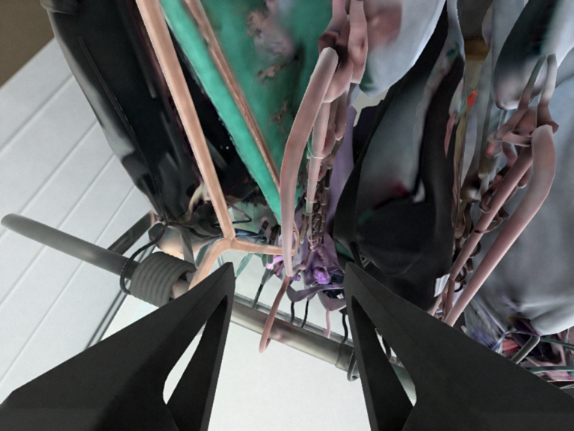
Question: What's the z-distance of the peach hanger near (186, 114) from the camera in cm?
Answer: 17.9cm.

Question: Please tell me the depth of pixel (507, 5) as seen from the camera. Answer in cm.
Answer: About 26.8cm.

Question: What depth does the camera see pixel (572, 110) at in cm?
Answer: I'd say 16.9cm.

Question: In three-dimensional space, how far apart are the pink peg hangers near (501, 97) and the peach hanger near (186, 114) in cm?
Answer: Approximately 22.0cm.

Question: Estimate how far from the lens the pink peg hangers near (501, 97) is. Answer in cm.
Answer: About 16.5cm.

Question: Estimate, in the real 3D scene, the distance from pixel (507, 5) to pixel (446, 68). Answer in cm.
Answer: Roughly 17.7cm in a straight line.

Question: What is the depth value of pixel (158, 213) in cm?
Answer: Depth: 29.3cm.

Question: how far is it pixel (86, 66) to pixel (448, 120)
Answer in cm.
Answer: Roughly 29.8cm in a straight line.

